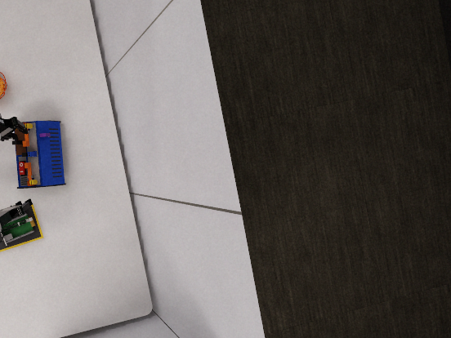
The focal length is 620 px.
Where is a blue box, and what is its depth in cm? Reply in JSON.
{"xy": [50, 127], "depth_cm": 188.0}
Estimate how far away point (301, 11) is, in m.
2.945
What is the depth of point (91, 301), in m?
2.018
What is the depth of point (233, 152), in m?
2.887
